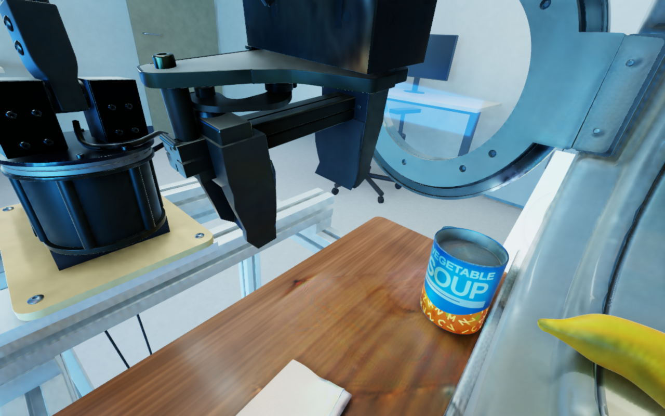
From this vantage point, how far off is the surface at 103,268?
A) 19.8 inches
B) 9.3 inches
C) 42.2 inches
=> B
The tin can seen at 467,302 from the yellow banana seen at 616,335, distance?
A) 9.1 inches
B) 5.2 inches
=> B
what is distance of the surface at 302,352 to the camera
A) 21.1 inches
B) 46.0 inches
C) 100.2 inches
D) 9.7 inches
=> D
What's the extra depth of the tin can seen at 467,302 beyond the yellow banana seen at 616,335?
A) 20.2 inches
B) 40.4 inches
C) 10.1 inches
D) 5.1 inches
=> D
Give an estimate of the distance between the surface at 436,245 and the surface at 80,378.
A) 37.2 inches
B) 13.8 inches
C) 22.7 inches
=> C
